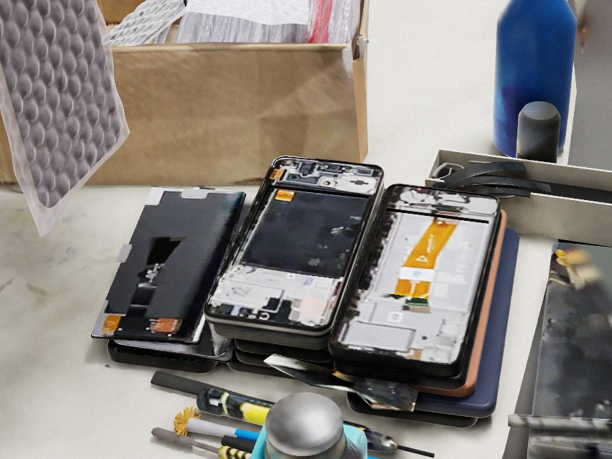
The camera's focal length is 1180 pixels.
What is the distance between the camera and the bubble wrap pouch at (x=56, y=138)?
A) 40cm B) 58cm
B) 58cm
Estimate depth: the phone cover at (x=217, y=343).
A) 68cm B) 112cm C) 41cm D) 183cm
A) 68cm
How far is the phone assembly at (x=290, y=280) from the black phone screen at (x=171, y=280)?
A) 5cm B) 8cm
B) 8cm
Range to the dark vial at (x=535, y=134)?
A) 76cm B) 133cm
A) 76cm
